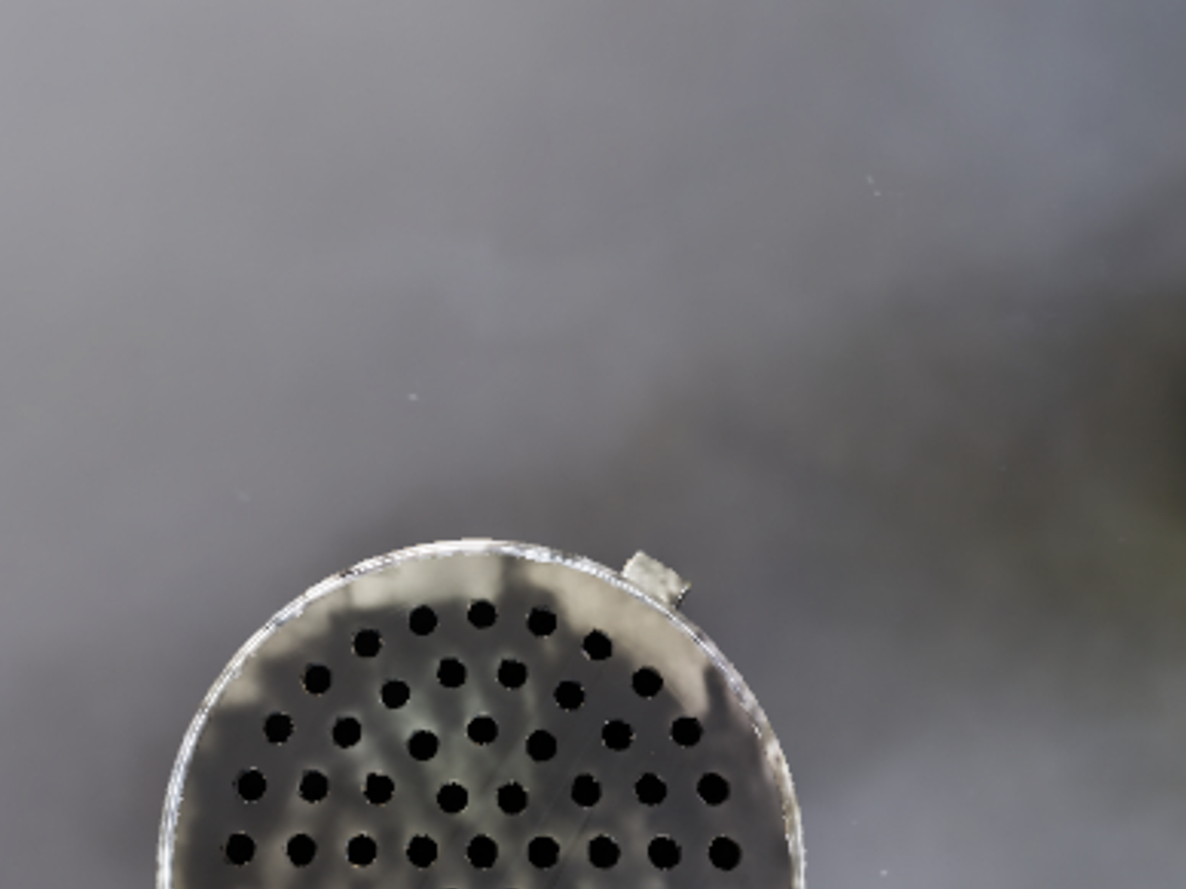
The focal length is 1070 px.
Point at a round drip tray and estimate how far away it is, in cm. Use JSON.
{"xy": [429, 832], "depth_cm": 15.2}
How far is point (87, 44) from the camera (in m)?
0.274
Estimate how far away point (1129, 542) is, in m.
0.243
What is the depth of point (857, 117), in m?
0.271
